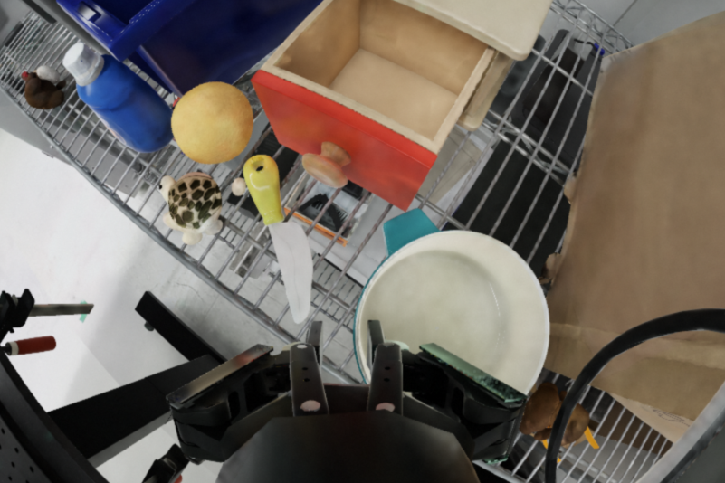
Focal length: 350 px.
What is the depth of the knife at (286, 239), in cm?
26.6
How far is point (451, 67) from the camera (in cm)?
23.7
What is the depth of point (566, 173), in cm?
28.1
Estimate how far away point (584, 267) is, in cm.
22.6
